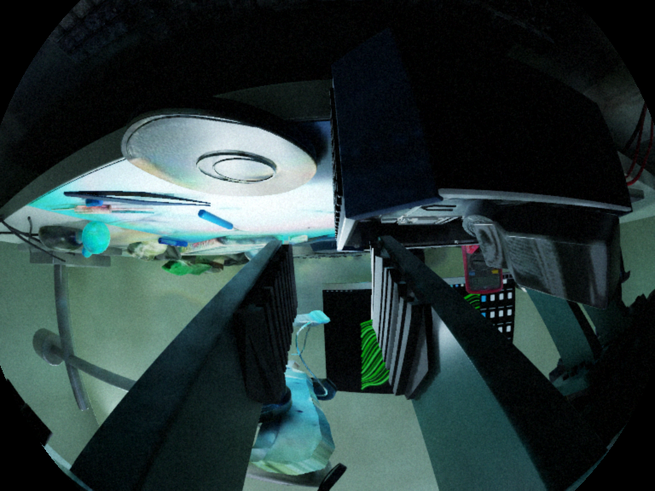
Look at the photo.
depth reading for the dark tweezers at <79, 193> (millimetres):
102
the round disc at <197, 128> depth from viewpoint (millimetres):
67
est. distance the round disc at <197, 128> to the dark tweezers at <79, 193> (millimetres):
136
